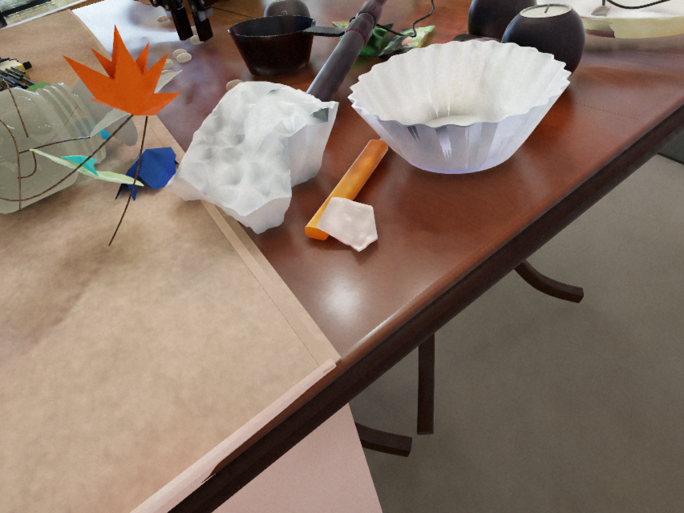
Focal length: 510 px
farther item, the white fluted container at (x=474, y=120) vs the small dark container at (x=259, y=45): small dark container
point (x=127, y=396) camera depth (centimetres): 25.1
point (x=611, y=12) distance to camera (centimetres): 54.9
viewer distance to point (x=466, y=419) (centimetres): 108.0
